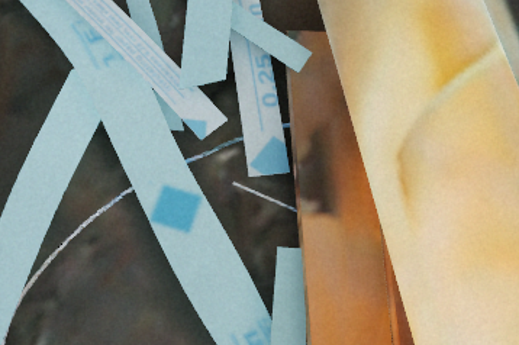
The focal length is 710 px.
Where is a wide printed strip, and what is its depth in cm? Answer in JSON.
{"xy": [119, 87], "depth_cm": 23.2}
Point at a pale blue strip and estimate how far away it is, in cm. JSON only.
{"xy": [68, 125], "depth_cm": 22.9}
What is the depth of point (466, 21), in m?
0.180
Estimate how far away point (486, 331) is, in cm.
15.0
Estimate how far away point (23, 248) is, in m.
0.212
